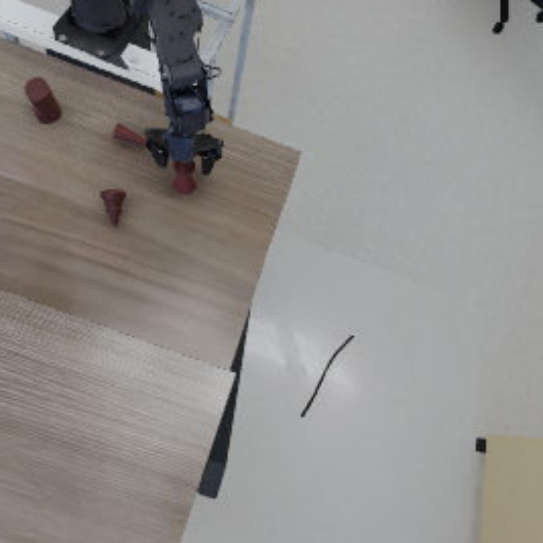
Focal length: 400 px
the spot at pixel (55, 291) further from lens than the spot at pixel (147, 379) yes
How far from the camera would you say the spot at pixel (194, 460) is? 38.6 centimeters
Please give distance of the spot at pixel (92, 94) from the spot at pixel (57, 37). 14.0 centimeters
i need the depth for the spot at pixel (212, 51) 75.1 centimeters
How far is the spot at pixel (92, 94) from where the picture was taken? 63.0 centimeters
Which is at a greater distance from the camera, the spot at pixel (57, 37) or the spot at pixel (112, 263)? the spot at pixel (57, 37)
Distance from the spot at pixel (112, 263) to the spot at pixel (55, 291)? 8.0 centimeters
